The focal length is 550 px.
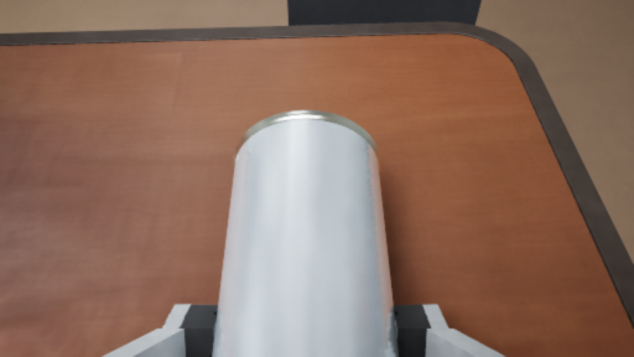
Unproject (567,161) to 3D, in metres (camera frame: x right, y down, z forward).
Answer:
(0.110, -0.007, 0.239)

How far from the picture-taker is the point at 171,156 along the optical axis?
241 mm

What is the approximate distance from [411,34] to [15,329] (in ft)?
0.76

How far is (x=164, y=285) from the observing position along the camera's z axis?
0.20 metres

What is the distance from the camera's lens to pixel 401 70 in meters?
0.28

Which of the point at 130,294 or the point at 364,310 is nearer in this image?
the point at 364,310

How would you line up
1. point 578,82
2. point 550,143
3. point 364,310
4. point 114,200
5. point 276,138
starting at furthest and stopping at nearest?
point 578,82
point 550,143
point 114,200
point 276,138
point 364,310

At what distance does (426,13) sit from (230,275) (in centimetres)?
30.7

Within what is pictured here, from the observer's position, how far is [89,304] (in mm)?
195

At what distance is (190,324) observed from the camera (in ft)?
0.51

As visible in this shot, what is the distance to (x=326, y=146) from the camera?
0.564 ft

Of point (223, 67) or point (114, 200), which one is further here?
point (223, 67)

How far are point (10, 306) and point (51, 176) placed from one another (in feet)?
0.20

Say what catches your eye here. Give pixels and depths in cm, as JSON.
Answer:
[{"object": "silver can", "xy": [323, 257], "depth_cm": 14.5}]

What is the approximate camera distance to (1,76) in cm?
27.6

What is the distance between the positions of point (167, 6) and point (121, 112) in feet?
4.93

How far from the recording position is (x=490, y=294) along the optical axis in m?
0.20

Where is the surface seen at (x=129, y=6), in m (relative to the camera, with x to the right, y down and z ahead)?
(-0.562, -0.514, 1.639)
